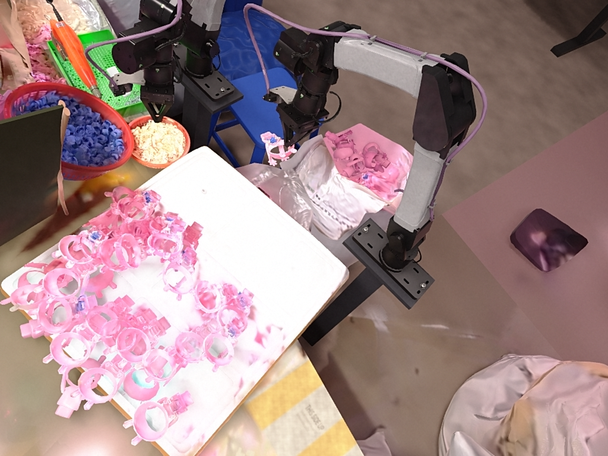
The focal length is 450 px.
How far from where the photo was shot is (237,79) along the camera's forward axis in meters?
1.52

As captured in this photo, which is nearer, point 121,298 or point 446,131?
point 446,131

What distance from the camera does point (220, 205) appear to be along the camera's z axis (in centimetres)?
96.4

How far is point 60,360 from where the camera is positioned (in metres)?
0.70

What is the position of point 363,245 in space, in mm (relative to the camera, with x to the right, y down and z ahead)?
(132, 39, 1005)

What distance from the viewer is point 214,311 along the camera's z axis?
78.3 centimetres

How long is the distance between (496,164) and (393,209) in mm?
1325

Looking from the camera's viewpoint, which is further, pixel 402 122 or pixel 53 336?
pixel 402 122

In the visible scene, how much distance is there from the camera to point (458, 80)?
2.346 ft

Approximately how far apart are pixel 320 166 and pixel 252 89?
0.42m

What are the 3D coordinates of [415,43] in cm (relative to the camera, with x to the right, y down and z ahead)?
(63.5, -105.5, 258.2)

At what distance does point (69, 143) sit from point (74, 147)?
0.02 meters

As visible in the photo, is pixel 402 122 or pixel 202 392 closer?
pixel 202 392

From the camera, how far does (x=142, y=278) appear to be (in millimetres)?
844

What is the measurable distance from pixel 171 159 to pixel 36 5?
1.763 ft

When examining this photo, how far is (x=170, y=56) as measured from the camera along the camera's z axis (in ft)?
3.00

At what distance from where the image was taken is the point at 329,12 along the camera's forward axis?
8.183 feet
